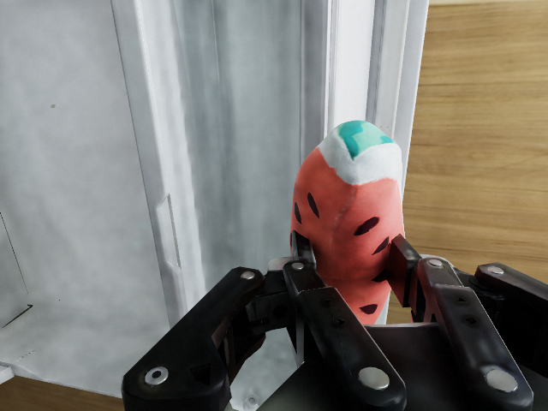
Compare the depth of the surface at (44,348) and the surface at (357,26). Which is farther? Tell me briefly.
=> Probably the surface at (44,348).
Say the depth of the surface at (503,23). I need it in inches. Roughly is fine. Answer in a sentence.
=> It's roughly 14 inches from the lens.
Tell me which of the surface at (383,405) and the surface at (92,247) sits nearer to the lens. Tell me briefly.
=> Looks like the surface at (383,405).
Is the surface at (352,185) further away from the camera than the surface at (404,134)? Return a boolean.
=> False
